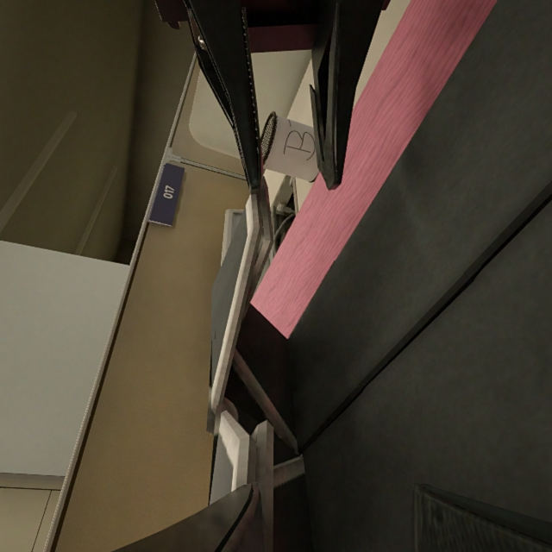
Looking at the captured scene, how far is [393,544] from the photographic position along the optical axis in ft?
0.408

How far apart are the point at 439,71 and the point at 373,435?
0.530ft

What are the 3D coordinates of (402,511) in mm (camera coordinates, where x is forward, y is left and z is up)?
(124, -41, -77)

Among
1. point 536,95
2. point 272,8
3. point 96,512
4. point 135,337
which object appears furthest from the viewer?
point 135,337

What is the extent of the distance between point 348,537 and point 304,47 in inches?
8.66

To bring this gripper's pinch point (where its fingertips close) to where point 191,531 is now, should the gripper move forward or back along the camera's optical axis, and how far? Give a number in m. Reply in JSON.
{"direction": "back", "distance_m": 0.031}

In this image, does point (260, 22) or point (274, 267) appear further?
point (274, 267)

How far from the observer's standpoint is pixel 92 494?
50.8 centimetres

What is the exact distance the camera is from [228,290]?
0.174m

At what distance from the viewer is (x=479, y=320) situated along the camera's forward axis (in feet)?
0.365

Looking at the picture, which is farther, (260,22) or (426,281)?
(260,22)

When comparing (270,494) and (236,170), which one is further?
(236,170)

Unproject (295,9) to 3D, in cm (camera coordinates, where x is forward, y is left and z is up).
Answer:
(16.8, -0.9, 11.8)

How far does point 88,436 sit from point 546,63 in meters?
0.631

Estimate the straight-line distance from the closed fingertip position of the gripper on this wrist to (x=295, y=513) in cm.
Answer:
11.7

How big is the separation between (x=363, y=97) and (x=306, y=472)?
22.7cm

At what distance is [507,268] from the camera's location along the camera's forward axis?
10.6 cm

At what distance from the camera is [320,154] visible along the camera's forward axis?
16.4cm

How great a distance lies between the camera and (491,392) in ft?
0.337

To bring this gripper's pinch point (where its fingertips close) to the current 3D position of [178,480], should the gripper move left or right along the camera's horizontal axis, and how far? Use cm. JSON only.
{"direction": "left", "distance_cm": 15.3}

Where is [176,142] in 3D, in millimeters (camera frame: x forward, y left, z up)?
(1074, 281, 376)

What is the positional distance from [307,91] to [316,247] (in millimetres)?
651

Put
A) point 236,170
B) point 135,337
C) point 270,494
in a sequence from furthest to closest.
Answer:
1. point 236,170
2. point 135,337
3. point 270,494

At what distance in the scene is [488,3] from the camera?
0.151m

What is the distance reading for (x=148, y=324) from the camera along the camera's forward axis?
692mm

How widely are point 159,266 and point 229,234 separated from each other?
161 millimetres

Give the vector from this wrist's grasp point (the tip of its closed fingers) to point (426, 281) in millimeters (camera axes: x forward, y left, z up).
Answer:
(66, -43, 44)
